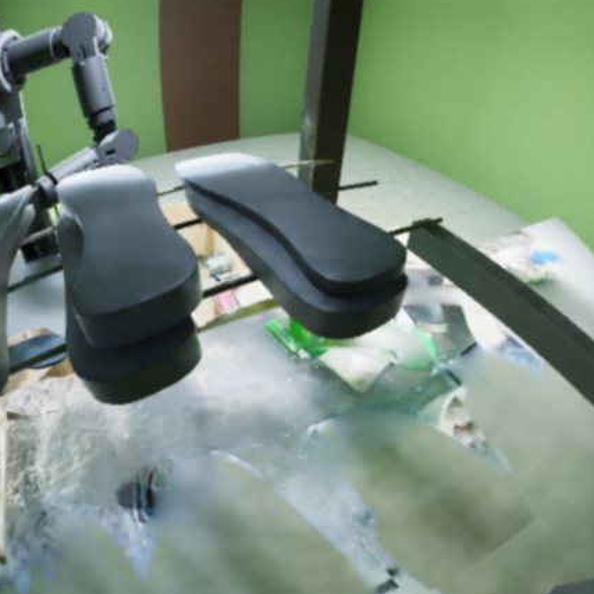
### how far away is the white scrap at (345, 363) from the camera in this shot
(Unit: cm) Round it.
43 cm

### Compare the depth of the sole at (114, 303) and the spot at (347, 317); which is closer to the camera?
The sole at (114, 303)

### In this picture, how far from the camera is the spot at (54, 178) in cm? Round it.
42 cm

### Can you tell if the spot at (146, 269) is closer to the camera than the spot at (281, 188)? Return a boolean.
True

### Could you work out the distance between the white scrap at (345, 363) and the sole at (114, 303) in cm? Round it.
36 cm

